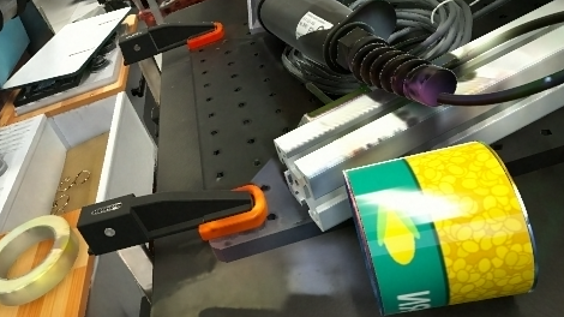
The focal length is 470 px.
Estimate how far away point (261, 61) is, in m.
0.418
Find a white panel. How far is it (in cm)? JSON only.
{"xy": [53, 59], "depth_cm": 99.7}
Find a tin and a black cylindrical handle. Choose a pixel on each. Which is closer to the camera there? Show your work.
Tin: pixel (424, 204), depth ≈ 17.8 cm
Black cylindrical handle: pixel (315, 25), depth ≈ 30.8 cm
Depths: 17.8 < 30.8
Answer: tin
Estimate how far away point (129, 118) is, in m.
0.875
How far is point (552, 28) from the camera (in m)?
0.267
